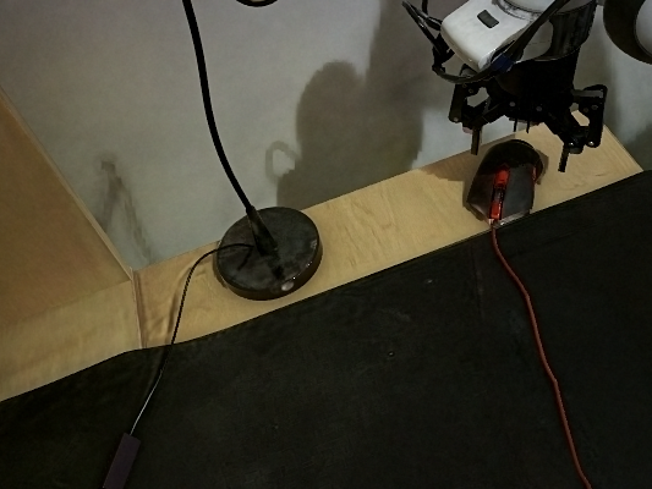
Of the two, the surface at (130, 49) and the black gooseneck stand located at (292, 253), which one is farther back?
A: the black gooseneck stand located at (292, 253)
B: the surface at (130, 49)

B: the surface at (130, 49)

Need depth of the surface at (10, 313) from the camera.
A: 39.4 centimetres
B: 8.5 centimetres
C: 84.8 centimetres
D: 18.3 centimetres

C: 84.8 centimetres

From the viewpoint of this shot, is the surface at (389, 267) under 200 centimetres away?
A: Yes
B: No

A: Yes

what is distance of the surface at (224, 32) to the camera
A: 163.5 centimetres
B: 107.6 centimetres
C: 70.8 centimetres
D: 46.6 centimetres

B: 107.6 centimetres

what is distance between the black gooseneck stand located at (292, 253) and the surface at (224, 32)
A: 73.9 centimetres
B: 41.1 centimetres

B: 41.1 centimetres

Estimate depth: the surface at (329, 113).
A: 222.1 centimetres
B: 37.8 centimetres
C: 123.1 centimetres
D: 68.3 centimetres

C: 123.1 centimetres

